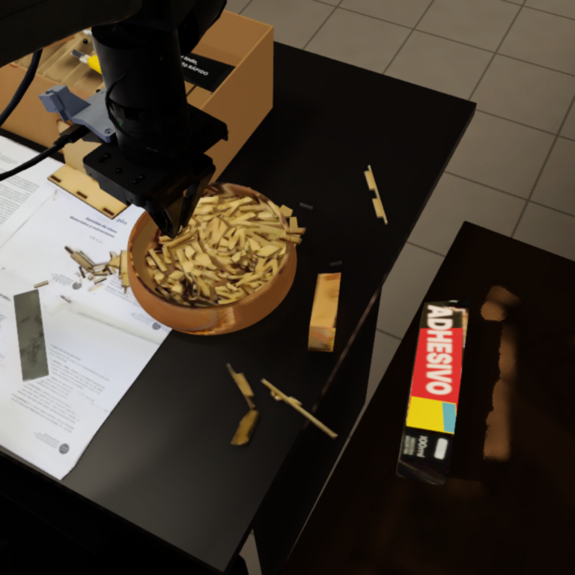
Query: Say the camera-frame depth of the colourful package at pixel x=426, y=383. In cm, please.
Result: It's roughly 71.2 centimeters from the lens.
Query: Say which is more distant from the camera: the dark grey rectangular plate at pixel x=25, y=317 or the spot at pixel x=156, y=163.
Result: The dark grey rectangular plate at pixel x=25, y=317, I'd say.
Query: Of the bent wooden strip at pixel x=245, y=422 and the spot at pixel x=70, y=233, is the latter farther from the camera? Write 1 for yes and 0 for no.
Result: 1
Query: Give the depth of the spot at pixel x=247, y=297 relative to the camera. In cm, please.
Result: 65.2 centimeters or so.
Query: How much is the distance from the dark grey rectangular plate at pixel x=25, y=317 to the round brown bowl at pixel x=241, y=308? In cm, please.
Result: Best guess: 21.2 centimeters.
